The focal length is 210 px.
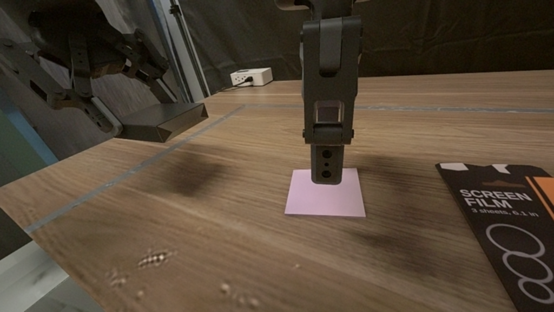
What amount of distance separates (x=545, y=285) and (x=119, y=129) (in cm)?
35.6

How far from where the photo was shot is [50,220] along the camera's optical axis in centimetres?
26.6

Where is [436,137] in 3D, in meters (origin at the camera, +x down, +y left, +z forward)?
(-0.026, -0.225, 0.298)

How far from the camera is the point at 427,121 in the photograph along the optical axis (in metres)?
0.345

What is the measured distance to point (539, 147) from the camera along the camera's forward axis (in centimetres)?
24.8

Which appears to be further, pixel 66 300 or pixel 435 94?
pixel 66 300

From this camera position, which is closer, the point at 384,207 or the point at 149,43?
the point at 384,207

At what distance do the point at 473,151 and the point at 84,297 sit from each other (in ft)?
4.594

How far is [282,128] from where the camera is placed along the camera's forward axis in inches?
15.95

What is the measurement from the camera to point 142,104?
1678 millimetres

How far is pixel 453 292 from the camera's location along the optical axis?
0.450 ft

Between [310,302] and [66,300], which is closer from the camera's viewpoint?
[310,302]

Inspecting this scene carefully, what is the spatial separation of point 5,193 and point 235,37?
714mm

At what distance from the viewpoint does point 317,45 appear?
0.308 feet

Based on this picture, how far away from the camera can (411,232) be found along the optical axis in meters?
0.178

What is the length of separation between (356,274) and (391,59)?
0.623 m

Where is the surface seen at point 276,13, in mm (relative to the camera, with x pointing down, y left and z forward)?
(-452, 3, 668)
